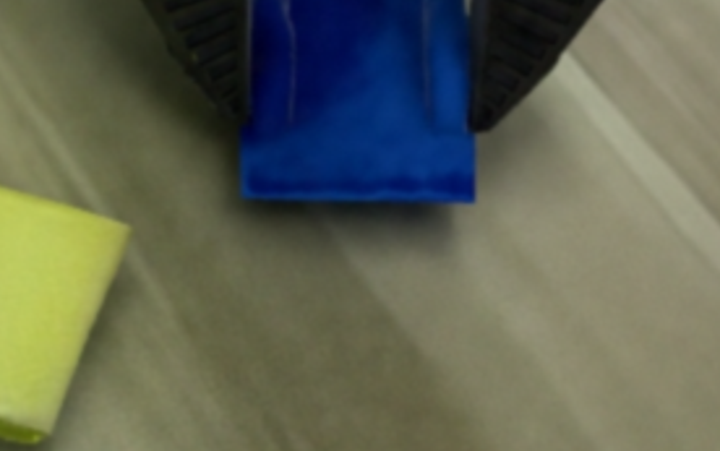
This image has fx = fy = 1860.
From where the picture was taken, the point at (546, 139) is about 0.439 meters away.
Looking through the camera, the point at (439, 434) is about 0.388 meters away.
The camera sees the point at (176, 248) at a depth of 0.406 meters.
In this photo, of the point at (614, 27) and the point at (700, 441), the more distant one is the point at (614, 27).
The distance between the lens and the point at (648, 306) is 0.415 meters.
